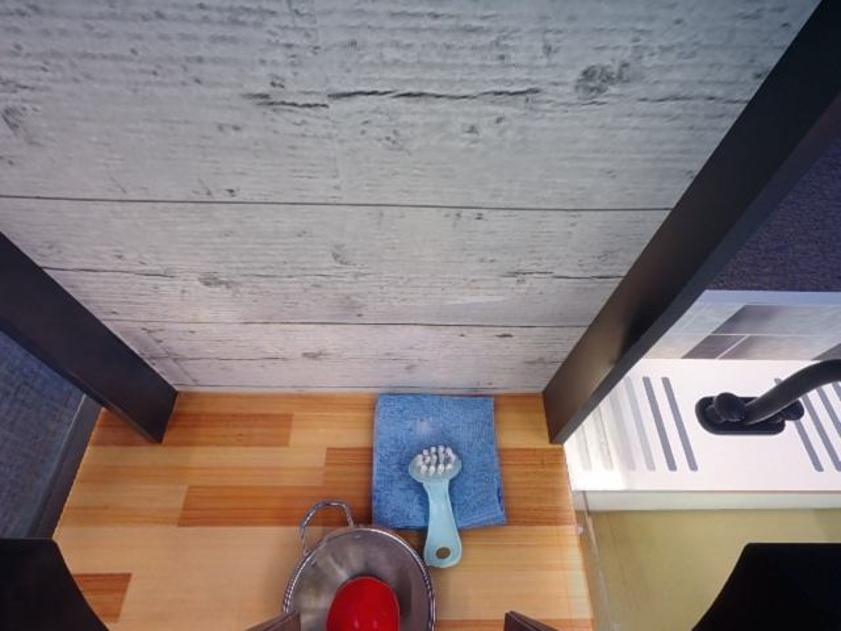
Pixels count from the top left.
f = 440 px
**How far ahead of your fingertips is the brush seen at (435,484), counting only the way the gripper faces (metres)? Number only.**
0.180

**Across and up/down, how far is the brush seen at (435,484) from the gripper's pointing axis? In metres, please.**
0.021 to the right / 0.084 down

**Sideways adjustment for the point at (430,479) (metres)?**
0.017 to the right

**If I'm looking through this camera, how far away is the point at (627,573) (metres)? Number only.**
0.415

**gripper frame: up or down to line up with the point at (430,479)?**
down

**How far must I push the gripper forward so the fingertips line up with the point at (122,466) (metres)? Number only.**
0.205

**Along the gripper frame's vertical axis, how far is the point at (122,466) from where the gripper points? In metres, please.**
0.081 down

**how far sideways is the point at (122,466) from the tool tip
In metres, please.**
0.225 to the left

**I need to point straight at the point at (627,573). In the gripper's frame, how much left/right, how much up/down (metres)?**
0.204 to the right / 0.217 down

